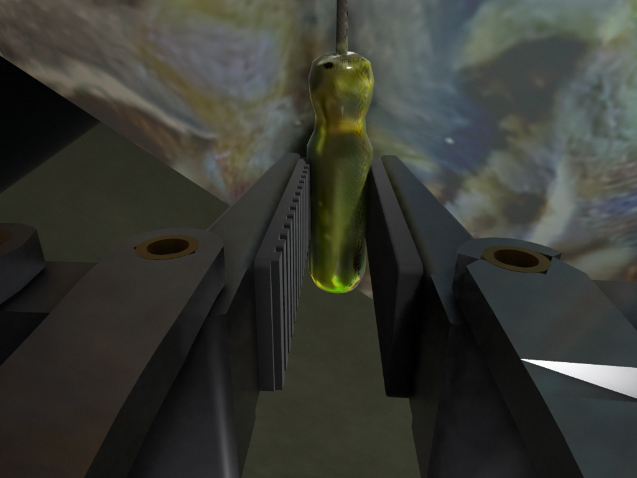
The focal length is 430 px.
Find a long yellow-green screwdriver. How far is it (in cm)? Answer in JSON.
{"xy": [344, 271], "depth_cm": 11.6}
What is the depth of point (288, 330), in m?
0.066
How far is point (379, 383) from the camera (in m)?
1.398
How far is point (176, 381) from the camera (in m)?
0.042
